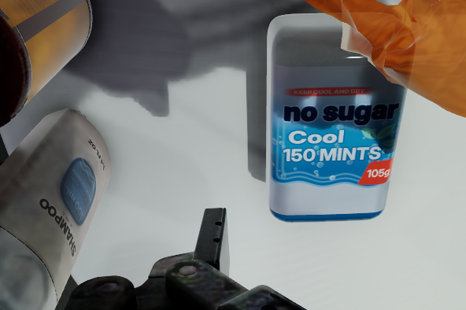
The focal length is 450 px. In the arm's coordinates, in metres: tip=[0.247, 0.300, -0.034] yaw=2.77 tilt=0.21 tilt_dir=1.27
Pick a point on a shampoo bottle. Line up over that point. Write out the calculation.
Shampoo bottle: pixel (55, 154)
Spot straight below the gripper: (323, 160)
Gap right in the image ≈ -0.116 m
Gap up in the image ≈ 0.011 m
Image right, in the arm's axes = (cos(yaw), sin(yaw)) = (cos(2.77), sin(2.77)) = (-0.932, 0.363)
Image up, in the arm's axes = (-sin(yaw), cos(yaw)) = (-0.363, -0.932)
Move = gap right * image right + gap up * image up = -0.116 * (-0.932, 0.363) + 0.011 * (-0.363, -0.932) = (0.104, -0.052) m
Target = tip + move = (0.247, 0.300) + (0.104, -0.052) = (0.351, 0.248) m
Distance to move = sqrt(0.104^2 + (-0.052)^2) = 0.116 m
Lined up before moving (within 0.02 m)? 0.116 >= 0.02, so no
